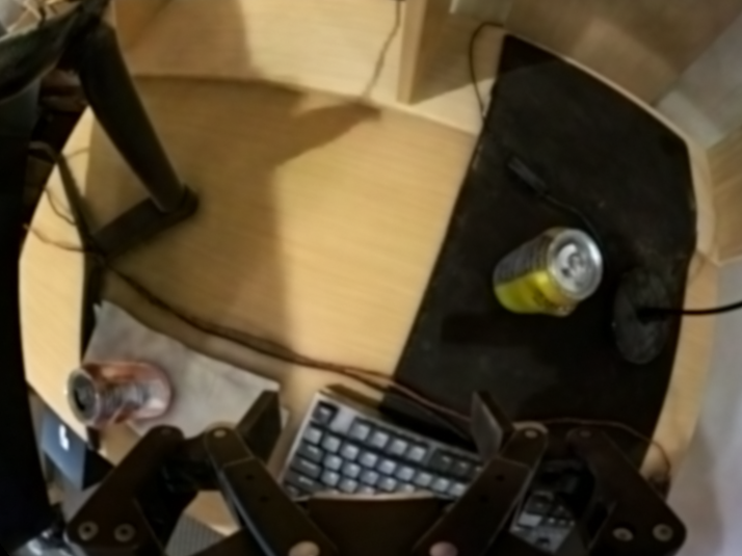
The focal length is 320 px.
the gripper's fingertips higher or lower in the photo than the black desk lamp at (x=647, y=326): lower
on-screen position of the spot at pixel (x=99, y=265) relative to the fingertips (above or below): above
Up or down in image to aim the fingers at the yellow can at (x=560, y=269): up
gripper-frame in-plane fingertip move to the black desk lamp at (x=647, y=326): 345 mm right, 21 mm down
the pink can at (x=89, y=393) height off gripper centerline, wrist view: 51 mm down
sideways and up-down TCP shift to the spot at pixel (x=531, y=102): 206 mm right, 271 mm up
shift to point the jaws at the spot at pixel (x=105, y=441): 377 mm left, 184 mm down
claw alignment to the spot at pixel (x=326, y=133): 62 mm left, 213 mm up
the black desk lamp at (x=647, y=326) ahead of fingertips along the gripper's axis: 159 mm
